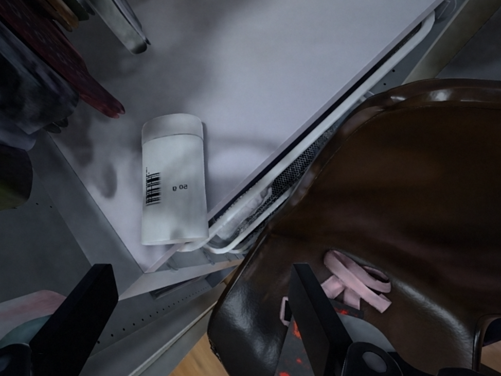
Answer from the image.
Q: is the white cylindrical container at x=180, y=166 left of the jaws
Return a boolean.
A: true
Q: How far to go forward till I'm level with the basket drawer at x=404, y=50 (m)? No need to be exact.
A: about 0.22 m
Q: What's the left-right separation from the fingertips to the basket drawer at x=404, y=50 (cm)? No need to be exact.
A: right: 23 cm
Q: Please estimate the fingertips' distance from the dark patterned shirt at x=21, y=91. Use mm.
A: about 117 mm
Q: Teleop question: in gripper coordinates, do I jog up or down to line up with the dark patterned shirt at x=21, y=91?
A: up
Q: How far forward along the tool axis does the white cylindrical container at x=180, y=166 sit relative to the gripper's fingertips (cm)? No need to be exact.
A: about 9 cm
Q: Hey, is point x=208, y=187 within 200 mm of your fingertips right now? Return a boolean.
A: true
